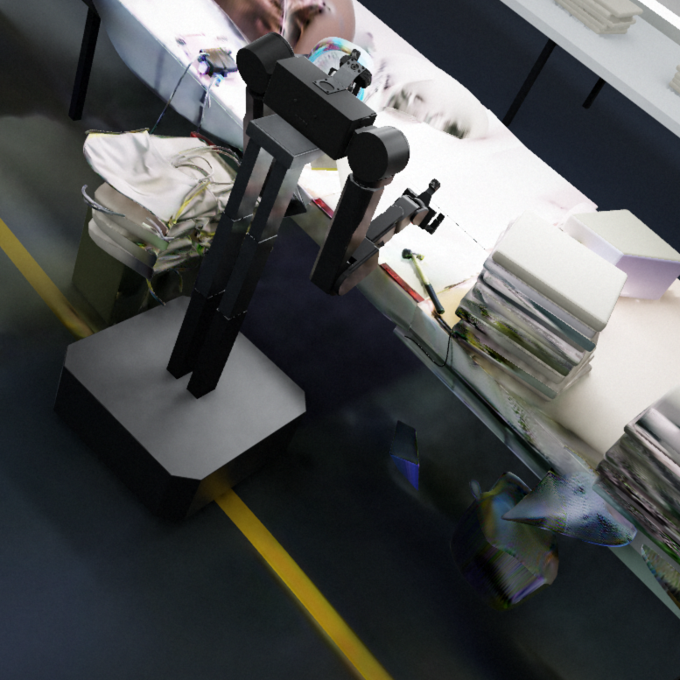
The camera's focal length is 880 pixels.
Prompt: Could you estimate how far the point at [263, 151] is from the camera?
Response: 2.22 meters.

Prompt: Find which of the point at [371, 510] and the point at [505, 258] lies farther from the camera.
Response: The point at [371, 510].

Prompt: Check whether the distance from the camera to the point at [282, 474] is below 4 meters. Return a boolean.
Response: True

Prompt: Okay, the point at [115, 142] versus the point at [456, 197]: which one's closer to the camera?
Response: The point at [115, 142].

Prompt: Range to the point at [583, 196]?
Response: 3.69 meters.

Prompt: What's the straight distance from the point at [115, 142] over to the point at [282, 474]?
Response: 1.21 meters.

Prompt: how far is it the point at [583, 196] to the point at [456, 197]
Response: 0.71 meters.

